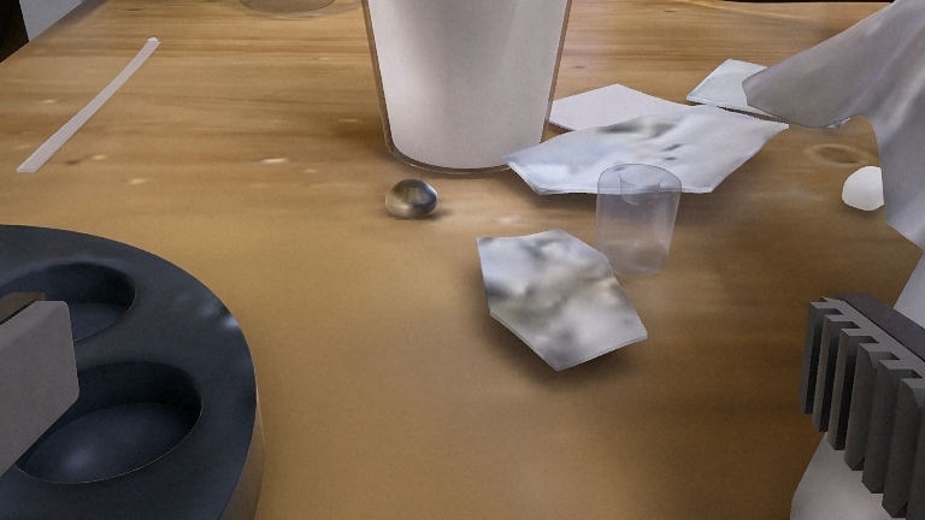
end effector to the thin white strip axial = 229 millimeters
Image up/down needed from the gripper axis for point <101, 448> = down
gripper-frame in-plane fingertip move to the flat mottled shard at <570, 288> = 31 millimeters right, 35 millimeters down
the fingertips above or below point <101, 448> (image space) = above
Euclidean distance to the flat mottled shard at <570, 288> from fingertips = 139 millimeters
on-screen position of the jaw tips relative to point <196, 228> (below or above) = below
